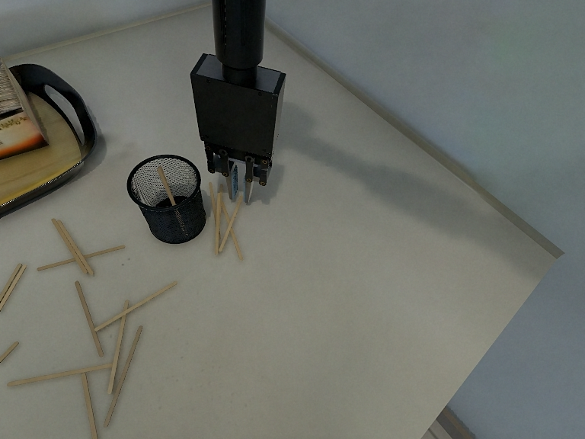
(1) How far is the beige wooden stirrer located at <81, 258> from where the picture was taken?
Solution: About 43.8 cm.
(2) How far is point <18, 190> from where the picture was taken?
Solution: About 48.0 cm.
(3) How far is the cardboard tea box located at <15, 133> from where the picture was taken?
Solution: About 48.0 cm.
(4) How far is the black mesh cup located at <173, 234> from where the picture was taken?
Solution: About 44.8 cm.
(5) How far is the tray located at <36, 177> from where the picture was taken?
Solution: About 49.4 cm.
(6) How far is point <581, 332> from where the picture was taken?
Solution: About 59.6 cm.
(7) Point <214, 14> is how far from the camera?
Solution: Point <214, 14> sits about 27.2 cm away.
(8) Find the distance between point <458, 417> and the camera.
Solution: Roughly 110.5 cm.
